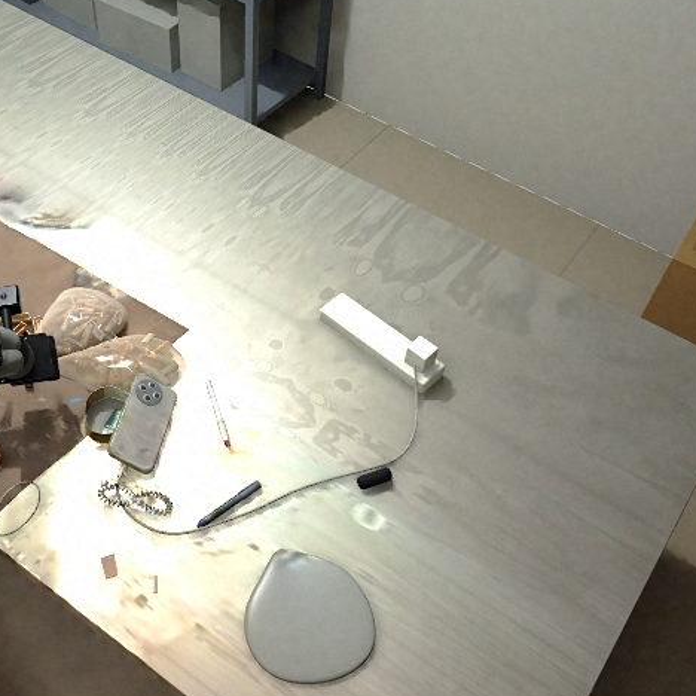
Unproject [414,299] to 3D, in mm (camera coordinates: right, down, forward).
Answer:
(117, -86, 1569)

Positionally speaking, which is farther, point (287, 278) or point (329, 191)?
point (329, 191)

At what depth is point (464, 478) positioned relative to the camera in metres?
1.33

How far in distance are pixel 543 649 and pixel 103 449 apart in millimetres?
693

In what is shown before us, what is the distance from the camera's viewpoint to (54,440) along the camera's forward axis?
4.263ft

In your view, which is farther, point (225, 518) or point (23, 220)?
point (23, 220)

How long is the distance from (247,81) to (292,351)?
152.6 centimetres

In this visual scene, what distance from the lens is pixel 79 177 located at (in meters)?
1.70

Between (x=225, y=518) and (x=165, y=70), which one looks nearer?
(x=225, y=518)

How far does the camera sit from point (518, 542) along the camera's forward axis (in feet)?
4.18

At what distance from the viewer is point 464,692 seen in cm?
112.1

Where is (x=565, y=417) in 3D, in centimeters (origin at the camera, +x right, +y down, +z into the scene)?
(35.2, 11.3, 143.1)

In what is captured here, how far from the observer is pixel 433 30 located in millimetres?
2775

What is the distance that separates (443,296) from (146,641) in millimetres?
795

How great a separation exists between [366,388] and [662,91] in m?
1.55

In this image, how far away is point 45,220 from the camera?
1610 mm

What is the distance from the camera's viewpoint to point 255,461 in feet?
4.31
